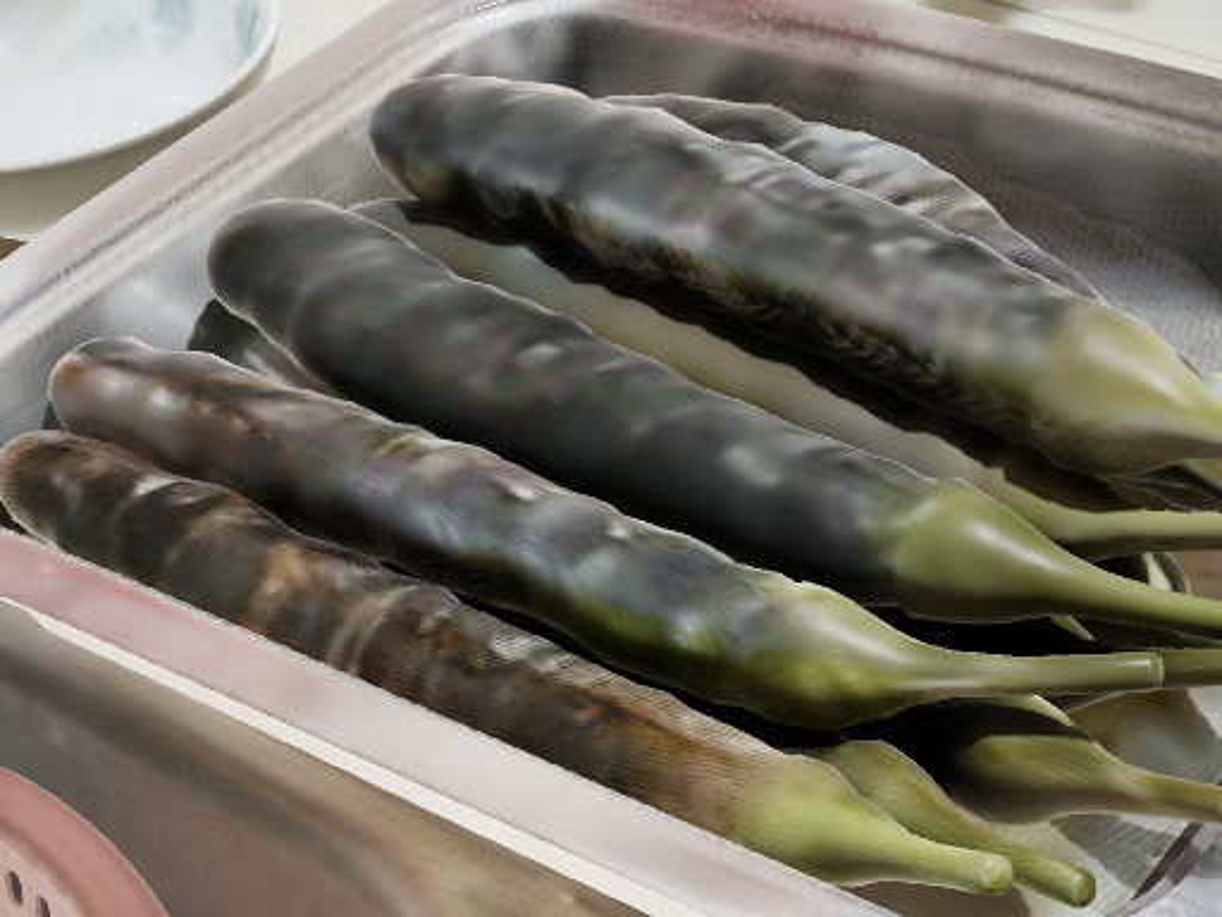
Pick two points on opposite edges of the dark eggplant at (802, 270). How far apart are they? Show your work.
Physical size ≈ 3.4 cm
Edges: (774, 341), (838, 184)
Apparent size = √((838 - 774)² + (341 - 184)²) = 170 px
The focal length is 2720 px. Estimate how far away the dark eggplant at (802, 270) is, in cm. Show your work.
Distance from the camera = focal length · physical size / apparent size = 2720 · 3.4 / 170 = 54.4 cm
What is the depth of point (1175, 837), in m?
0.490
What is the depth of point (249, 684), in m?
0.465
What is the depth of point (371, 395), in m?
0.540
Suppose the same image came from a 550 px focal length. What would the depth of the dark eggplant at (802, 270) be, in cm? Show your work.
Distance from the camera = focal length · physical size / apparent size = 550 · 3.4 / 170 = 11.0 cm
